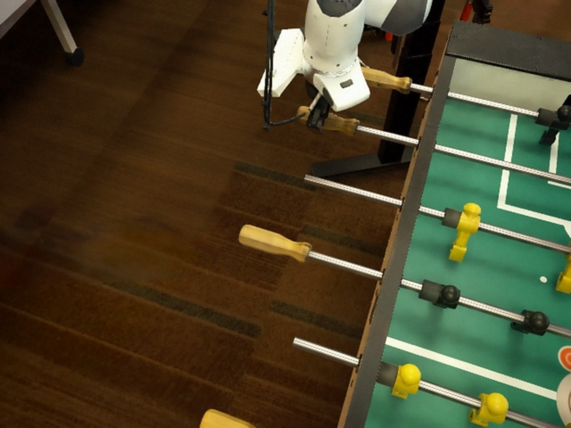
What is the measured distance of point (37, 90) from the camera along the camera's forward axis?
218.3cm

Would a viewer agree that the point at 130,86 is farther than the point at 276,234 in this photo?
Yes

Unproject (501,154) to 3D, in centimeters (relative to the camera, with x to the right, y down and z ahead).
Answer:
(45.3, -12.4, 103.7)

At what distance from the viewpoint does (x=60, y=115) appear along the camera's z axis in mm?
2103

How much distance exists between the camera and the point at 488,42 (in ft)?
3.451

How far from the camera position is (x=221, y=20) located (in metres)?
2.429

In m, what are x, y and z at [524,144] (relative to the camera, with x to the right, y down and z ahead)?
(0.506, -0.147, 1.051)

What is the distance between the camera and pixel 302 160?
1962mm

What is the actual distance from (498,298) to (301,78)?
156.4cm

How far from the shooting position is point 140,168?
1.951m

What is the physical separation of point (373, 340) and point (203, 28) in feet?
6.752

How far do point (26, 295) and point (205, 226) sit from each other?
25.24 inches

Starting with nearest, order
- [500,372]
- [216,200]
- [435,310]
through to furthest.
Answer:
[500,372] → [435,310] → [216,200]

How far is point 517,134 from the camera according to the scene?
1.067 metres

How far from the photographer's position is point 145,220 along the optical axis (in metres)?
1.822

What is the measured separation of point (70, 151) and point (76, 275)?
567 mm

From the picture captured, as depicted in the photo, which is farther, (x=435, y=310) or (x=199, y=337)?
(x=199, y=337)
